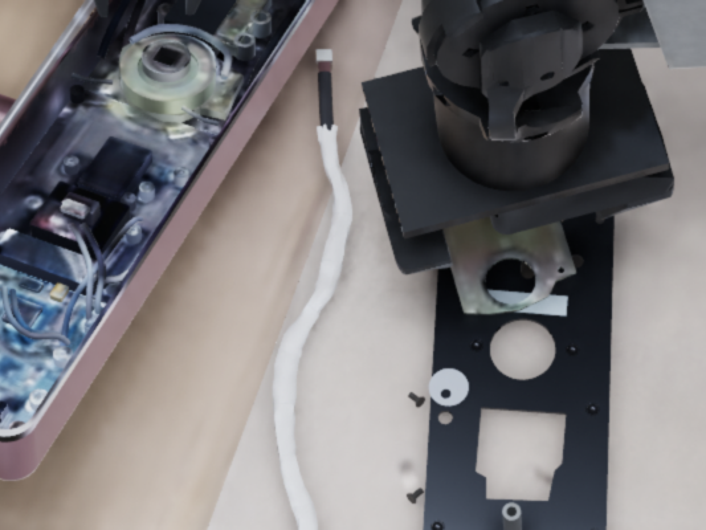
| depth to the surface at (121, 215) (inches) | 35 |
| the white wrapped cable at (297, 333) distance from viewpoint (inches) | 38 |
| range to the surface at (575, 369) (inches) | 37 |
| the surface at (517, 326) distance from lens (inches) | 38 |
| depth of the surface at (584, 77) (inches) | 32 |
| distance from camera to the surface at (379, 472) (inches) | 37 |
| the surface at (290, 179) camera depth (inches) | 39 |
